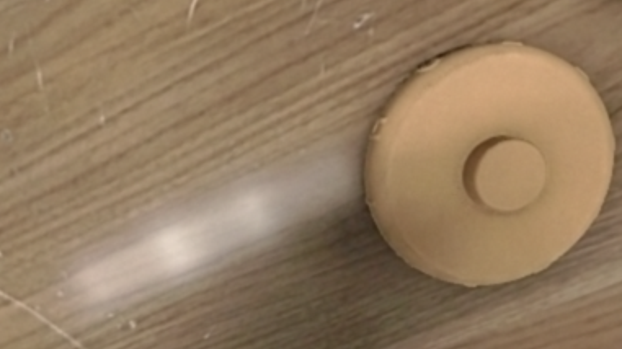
Measured from the camera, the orange disc @ <472, 214> is 14.5 cm away.
The estimated width of the orange disc @ <472, 214> is 9.1 cm.
